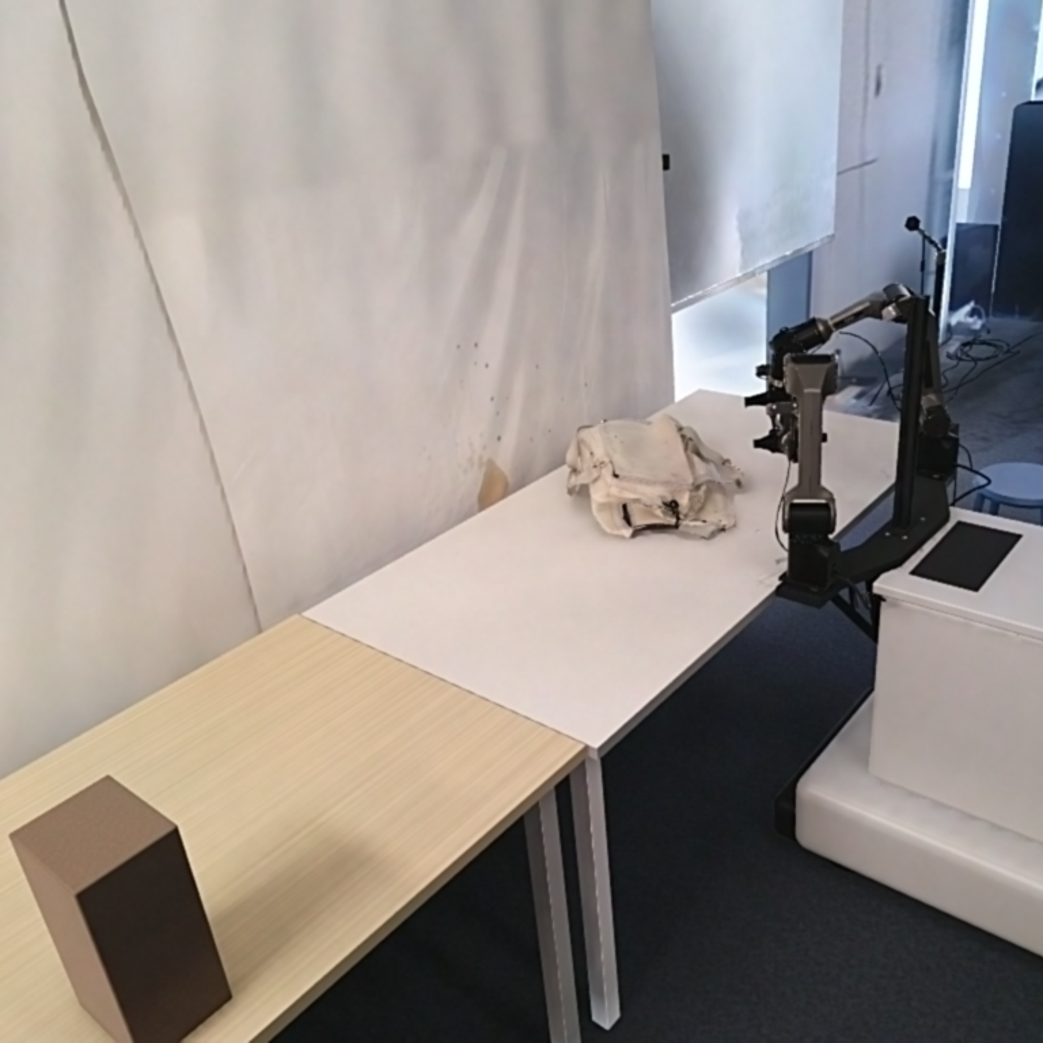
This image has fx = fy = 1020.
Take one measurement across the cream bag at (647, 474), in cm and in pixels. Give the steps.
Actual size ≈ 42.2 cm
Endpoints: (569, 472), (744, 478)
Size in pixels = √((744 − 569)² + (478 − 472)²) = 175 px
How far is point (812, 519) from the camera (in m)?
1.88
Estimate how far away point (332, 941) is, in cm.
129.4
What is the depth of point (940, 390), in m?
2.26
